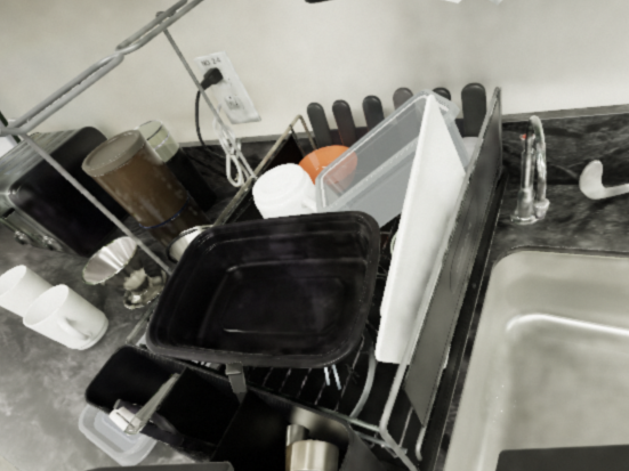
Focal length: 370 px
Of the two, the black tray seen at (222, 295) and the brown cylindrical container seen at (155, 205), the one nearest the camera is the black tray.
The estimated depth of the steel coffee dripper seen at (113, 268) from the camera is 0.694 m.
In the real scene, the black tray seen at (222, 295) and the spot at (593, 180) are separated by 0.413 m, point to point.
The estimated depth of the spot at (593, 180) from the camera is 0.373 m.
